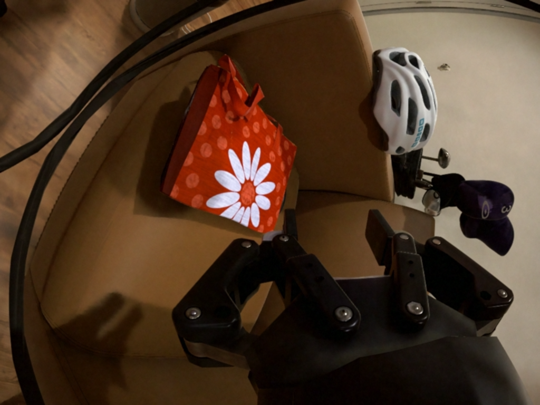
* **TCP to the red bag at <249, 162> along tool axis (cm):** 24
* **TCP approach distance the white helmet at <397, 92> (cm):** 26
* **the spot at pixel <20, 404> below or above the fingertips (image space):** below
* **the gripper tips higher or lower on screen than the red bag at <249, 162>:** lower
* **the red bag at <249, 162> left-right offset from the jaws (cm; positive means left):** 9
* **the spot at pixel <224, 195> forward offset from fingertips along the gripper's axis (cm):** 18
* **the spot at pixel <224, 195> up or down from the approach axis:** down
